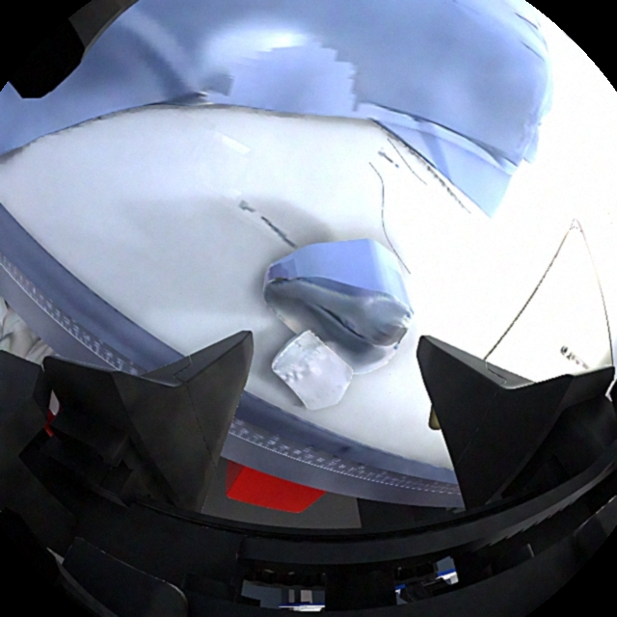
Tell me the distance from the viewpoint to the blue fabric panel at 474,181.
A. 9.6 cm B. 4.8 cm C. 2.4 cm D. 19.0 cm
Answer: A
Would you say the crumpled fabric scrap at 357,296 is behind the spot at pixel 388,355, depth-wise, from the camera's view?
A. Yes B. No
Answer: B
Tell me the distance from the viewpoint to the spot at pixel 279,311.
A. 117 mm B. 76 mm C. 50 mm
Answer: A
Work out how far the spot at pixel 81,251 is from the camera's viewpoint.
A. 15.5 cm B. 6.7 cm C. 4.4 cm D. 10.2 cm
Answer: D
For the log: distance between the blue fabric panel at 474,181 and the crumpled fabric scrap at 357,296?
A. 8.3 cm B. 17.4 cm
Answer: A
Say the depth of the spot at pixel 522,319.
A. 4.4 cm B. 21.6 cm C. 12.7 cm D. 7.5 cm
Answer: C
